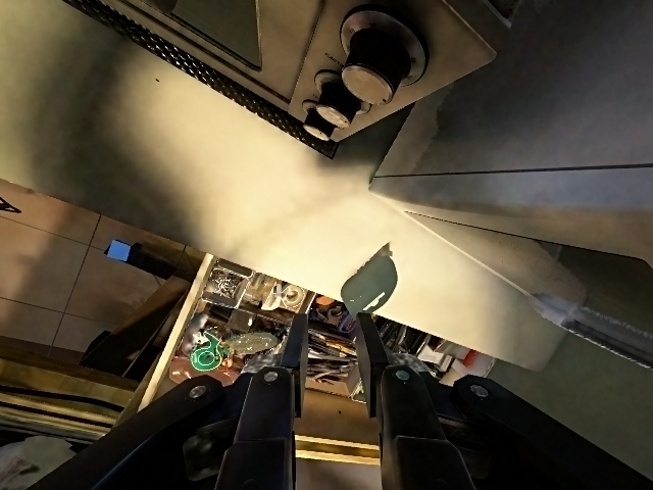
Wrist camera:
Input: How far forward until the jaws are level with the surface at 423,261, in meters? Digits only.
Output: 0.295
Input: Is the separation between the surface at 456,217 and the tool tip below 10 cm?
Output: no
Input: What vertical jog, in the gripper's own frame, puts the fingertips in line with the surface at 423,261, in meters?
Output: 0.046 down
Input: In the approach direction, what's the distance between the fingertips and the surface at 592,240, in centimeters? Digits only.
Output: 1.5
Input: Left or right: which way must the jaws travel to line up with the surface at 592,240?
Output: right
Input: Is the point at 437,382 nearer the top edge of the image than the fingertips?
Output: no
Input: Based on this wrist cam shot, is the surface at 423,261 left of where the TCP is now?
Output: no
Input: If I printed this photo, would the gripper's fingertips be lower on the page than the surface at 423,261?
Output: yes
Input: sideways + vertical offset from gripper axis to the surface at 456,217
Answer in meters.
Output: 0.105 right / 0.048 up
